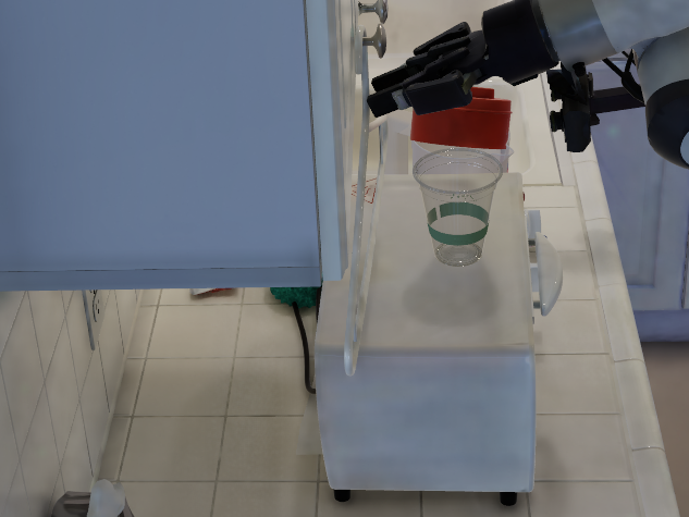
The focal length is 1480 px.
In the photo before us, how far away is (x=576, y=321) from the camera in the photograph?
6.082ft

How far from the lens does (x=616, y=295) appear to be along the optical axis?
6.206 feet

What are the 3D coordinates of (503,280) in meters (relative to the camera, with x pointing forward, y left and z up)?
(1.578, -0.167, -0.022)

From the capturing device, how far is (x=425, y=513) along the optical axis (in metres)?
1.582

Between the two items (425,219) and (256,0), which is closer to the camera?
(256,0)

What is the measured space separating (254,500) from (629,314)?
1.802ft

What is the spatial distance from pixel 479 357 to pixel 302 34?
571 millimetres

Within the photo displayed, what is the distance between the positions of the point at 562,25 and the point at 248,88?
405mm

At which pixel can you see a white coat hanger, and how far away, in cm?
[352,342], 130.7 cm

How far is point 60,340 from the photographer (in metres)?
1.489

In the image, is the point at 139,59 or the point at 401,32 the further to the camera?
the point at 401,32

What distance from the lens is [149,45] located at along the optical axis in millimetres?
998

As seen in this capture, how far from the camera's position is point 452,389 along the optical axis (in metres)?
1.496

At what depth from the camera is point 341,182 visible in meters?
1.063

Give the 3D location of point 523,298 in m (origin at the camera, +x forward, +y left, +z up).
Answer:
(1.546, -0.183, -0.041)

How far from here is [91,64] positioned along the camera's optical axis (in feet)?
3.306

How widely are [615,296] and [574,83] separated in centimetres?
57.9
